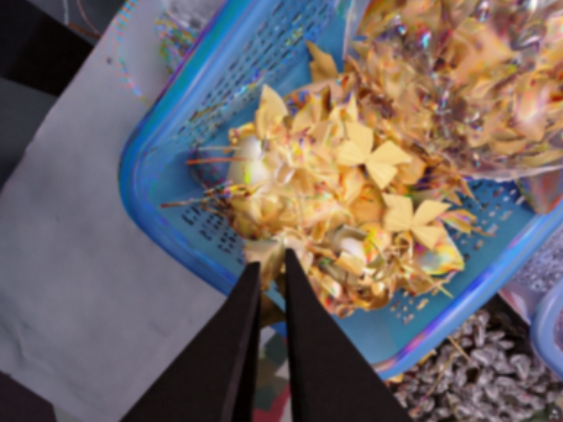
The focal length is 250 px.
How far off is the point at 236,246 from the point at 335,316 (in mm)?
90

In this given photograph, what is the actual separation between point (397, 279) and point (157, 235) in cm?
14.7

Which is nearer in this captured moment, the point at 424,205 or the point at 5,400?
the point at 424,205

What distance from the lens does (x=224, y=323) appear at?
0.063 m

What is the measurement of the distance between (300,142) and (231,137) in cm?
4.7

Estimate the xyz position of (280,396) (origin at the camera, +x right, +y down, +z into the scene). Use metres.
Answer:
(-0.002, 0.173, 0.236)

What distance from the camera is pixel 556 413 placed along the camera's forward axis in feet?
0.766

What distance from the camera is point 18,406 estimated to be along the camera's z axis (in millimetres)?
1063

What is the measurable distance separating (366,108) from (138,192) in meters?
0.143

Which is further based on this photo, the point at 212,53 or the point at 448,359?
the point at 448,359

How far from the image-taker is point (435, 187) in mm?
170

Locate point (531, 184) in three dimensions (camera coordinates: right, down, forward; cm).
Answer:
(14.1, -1.5, 14.4)

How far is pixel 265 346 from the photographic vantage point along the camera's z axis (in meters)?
0.228

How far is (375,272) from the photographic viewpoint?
0.504 ft

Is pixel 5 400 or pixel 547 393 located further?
pixel 5 400

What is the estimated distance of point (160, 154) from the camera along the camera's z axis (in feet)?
0.488

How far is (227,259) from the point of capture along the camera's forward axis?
15.1 cm
